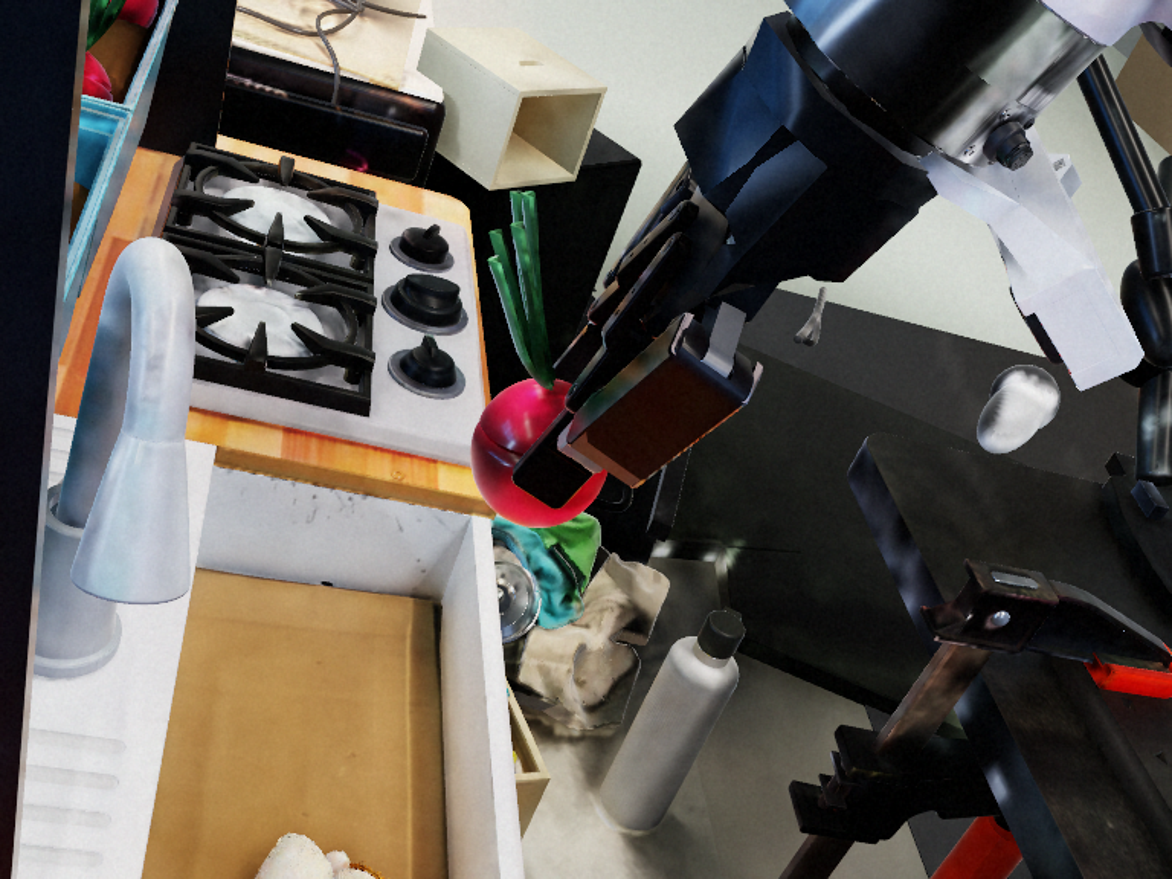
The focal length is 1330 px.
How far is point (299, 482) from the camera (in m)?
0.744
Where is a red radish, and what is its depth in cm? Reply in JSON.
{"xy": [510, 409], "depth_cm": 47.2}
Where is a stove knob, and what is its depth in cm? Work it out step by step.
Pixel: (441, 302)
Endpoints: (393, 288), (462, 311)
Apparent size = sqrt((462 - 393)**2 + (311 - 288)**2) = 73 px
True size ~ 4.7 cm
Depth = focal length * true size / apparent size = 1330 * 4.7 / 73 = 85.6 cm
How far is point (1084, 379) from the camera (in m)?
0.385
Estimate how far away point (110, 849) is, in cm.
50.6
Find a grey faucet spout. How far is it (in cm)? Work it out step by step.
Pixel: (127, 515)
Endpoints: (122, 602), (129, 245)
Apparent size = sqrt((129 - 122)**2 + (602 - 245)**2) = 357 px
True size ~ 11.9 cm
Depth = focal length * true size / apparent size = 1330 * 11.9 / 357 = 44.3 cm
